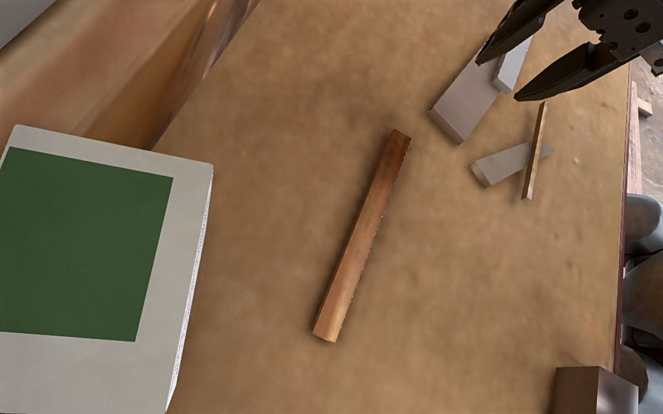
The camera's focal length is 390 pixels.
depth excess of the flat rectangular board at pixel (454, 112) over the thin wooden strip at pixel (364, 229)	0.063 m
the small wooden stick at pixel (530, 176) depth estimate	0.327 m
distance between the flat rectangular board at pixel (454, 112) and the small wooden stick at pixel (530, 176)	0.084 m
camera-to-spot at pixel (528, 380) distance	0.280 m
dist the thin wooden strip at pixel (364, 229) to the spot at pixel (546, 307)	0.166 m
